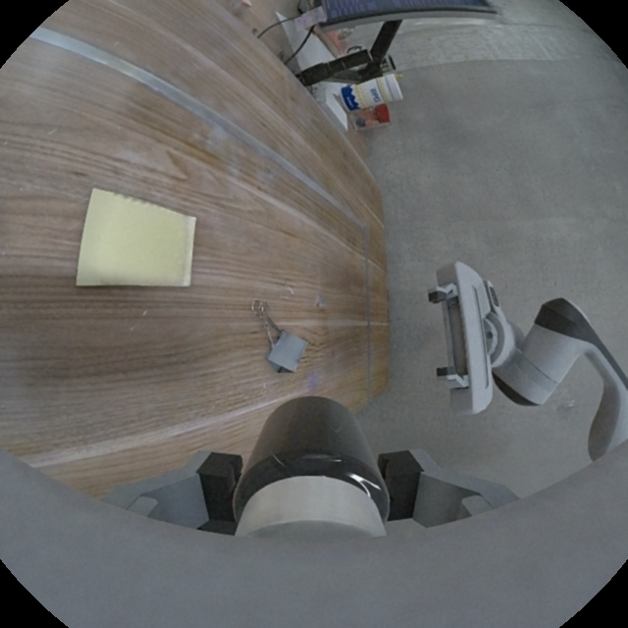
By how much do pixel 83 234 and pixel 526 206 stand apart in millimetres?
1088

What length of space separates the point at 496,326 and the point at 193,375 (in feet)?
1.273

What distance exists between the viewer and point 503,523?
27 millimetres

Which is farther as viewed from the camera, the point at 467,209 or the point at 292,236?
the point at 467,209

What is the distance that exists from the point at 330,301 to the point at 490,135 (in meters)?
0.935

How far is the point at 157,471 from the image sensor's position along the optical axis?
7.79 inches

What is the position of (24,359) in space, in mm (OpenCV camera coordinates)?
(-199, 31, 111)

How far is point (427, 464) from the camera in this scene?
0.067 metres

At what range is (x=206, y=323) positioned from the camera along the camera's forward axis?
0.269 metres

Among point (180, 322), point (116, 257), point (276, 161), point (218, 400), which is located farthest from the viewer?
point (276, 161)

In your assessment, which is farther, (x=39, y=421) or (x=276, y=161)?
(x=276, y=161)

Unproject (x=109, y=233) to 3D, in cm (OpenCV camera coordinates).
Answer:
(-16.3, -6.5, 17.0)

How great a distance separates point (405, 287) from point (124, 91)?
90.0cm

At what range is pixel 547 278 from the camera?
0.656m

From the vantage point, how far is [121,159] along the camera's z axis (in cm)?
17.3

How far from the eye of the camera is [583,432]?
0.541m

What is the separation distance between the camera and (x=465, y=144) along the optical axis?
786mm
